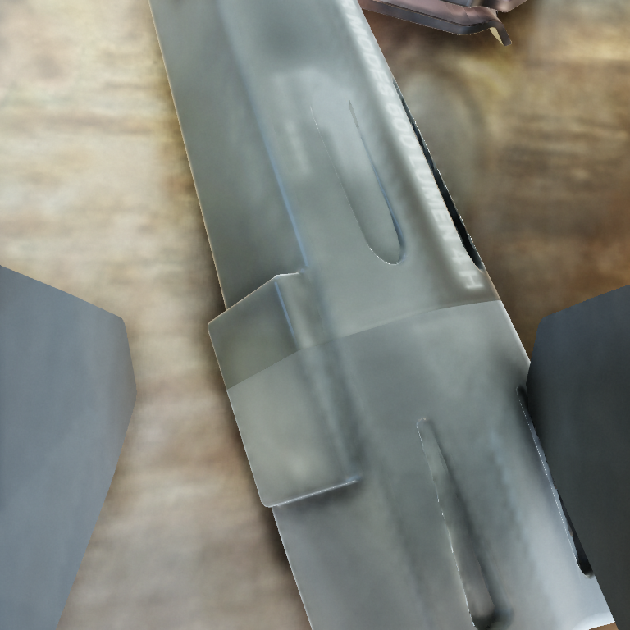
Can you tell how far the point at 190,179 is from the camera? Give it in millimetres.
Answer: 115 millimetres
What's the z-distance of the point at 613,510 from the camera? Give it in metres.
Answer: 0.065 metres
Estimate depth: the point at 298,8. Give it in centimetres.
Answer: 9.4 centimetres
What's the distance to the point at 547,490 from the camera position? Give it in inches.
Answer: 3.3 inches
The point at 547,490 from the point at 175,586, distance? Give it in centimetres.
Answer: 5.2 centimetres
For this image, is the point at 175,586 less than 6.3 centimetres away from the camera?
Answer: nope
